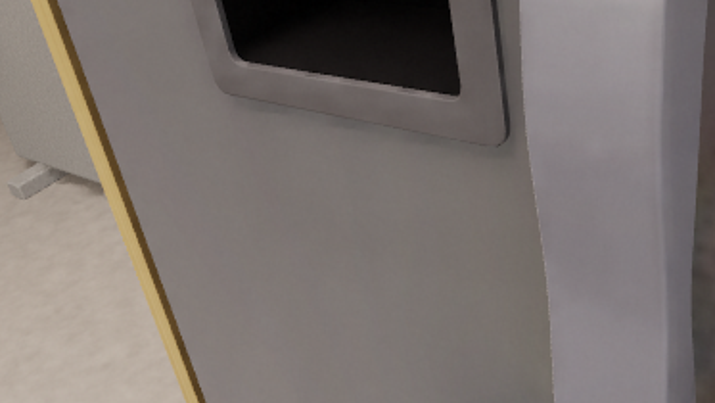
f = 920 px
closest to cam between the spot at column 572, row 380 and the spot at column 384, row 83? the spot at column 572, row 380
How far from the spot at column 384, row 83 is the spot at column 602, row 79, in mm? roughly 99 mm
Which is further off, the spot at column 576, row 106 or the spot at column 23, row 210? the spot at column 23, row 210
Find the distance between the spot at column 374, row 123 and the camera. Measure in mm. roughly 252 mm
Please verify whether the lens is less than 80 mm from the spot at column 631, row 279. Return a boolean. false
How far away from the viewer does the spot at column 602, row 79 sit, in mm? roughly 153 mm
